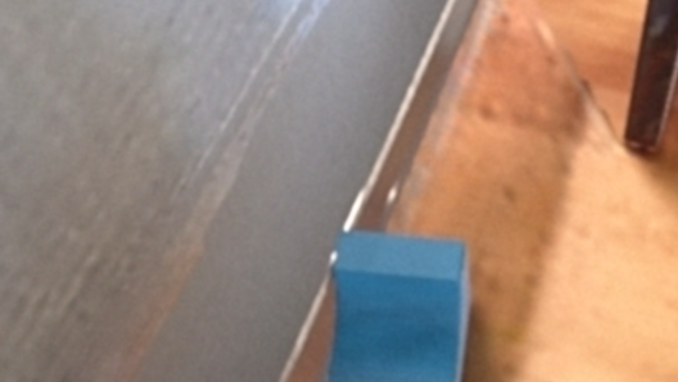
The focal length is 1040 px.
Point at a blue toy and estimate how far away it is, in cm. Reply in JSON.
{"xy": [406, 336], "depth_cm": 24.6}
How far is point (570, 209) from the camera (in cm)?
28.1
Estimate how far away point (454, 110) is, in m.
0.30
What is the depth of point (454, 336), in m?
0.24
